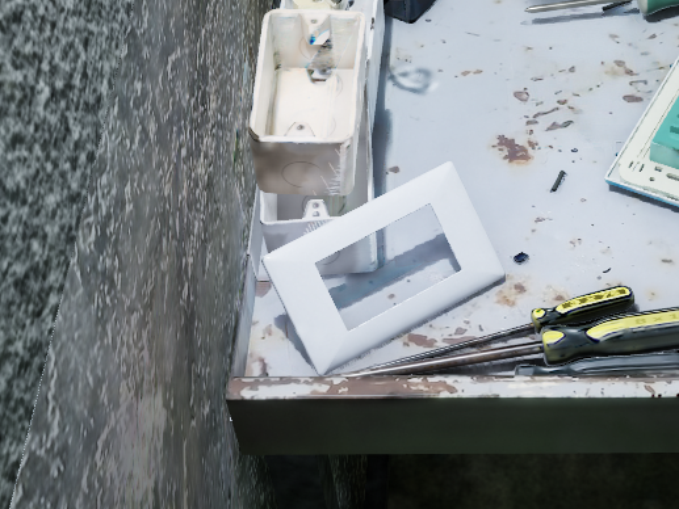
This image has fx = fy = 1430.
Range to the spot at pixel (28, 116)? (in cm) No need to be exact.
45

Quick check: how far is the spot at pixel (608, 106) from the white cover plate at (298, 286)? (in cm) No need to be exact.
25

the depth at the white cover plate at (298, 286)? (in cm) No need to be exact.
75

Tell me the distance from the viewpoint to the large black yellow screwdriver at (553, 344). (in cm) No need to be exact.
73

Work out how much farther the cream wall box at (290, 144) lies from the camera than the spot at pixel (8, 12) does. (in cm) No need to be exact.
31

Is the small black yellow screwdriver at (583, 310) at less than 100 centimeters from the camera?
yes

Is the spot at pixel (344, 297) in excess of 200 centimeters from the lens?
no

Compute the norm of the vector from the large black yellow screwdriver at (553, 344) to the small black yellow screwdriver at (583, 310). (in cm) No need to be exact.
3

